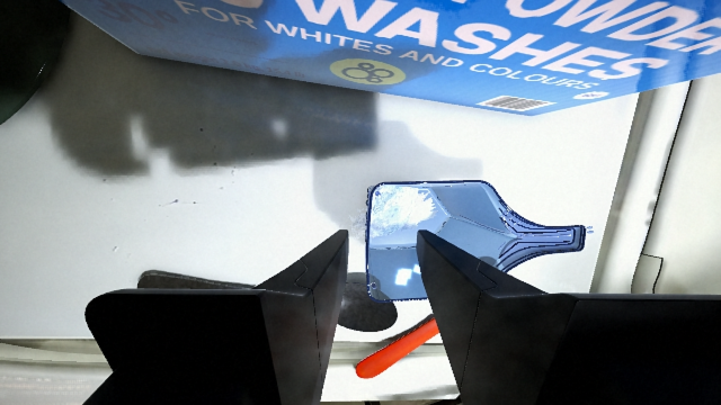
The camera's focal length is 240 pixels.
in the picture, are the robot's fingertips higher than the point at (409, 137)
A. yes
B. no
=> B.
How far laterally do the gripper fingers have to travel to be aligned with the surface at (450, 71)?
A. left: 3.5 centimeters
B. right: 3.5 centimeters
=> B.
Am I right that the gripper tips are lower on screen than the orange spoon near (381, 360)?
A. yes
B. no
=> B.
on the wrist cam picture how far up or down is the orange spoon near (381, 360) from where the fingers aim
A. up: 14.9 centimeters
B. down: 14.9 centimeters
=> B.
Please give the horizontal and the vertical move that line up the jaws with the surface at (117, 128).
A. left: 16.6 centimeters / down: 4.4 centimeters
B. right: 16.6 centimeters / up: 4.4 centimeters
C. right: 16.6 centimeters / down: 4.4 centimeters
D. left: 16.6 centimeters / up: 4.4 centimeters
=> D.
